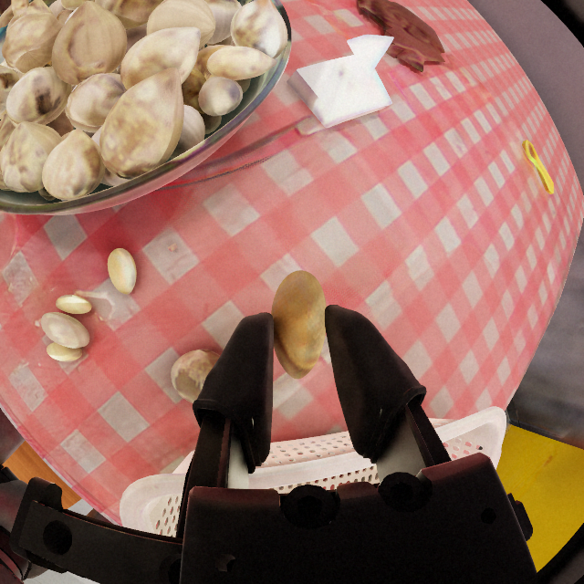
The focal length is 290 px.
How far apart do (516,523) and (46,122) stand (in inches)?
9.30

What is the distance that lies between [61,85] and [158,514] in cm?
26.5

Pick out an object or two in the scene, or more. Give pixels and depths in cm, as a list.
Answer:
- garlic (242,67): 12.2 cm

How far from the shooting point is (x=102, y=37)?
8.3 centimetres

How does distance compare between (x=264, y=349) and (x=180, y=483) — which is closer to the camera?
(x=264, y=349)

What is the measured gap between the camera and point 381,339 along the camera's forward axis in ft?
0.228

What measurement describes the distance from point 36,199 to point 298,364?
195 mm

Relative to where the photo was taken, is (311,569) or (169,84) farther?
(169,84)

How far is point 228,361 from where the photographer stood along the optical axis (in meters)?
0.064

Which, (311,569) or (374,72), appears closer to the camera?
(311,569)

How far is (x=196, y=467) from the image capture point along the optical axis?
0.047 meters

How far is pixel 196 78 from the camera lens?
13.0cm

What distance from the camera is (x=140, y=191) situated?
0.432ft

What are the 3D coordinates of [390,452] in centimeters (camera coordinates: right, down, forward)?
(2.2, 3.7, 5.7)

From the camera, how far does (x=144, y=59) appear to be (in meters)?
0.091

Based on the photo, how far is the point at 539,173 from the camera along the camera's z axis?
1.239 feet

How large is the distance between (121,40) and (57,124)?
7.7 cm

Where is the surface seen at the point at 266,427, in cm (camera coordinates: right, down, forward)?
(-0.6, 3.1, 6.1)
